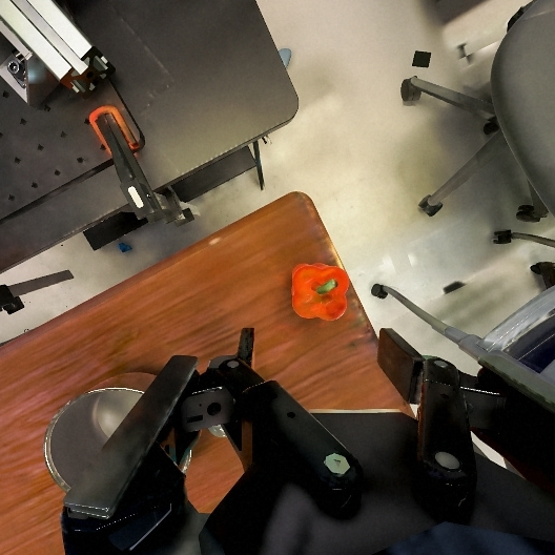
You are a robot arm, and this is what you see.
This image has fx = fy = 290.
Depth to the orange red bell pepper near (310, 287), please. 22.0 cm, roughly.
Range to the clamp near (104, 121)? I'd estimate 24.5 cm.
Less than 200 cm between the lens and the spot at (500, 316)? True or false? true
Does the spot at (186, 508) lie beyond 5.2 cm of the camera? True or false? true
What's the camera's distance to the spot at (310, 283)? Depth: 22.0 cm.
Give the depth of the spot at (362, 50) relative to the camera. Approximately 92.0 cm.
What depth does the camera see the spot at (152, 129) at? I'd estimate 27.7 cm.
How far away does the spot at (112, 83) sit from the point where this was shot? The camera is 26.2 cm from the spot at (112, 83).
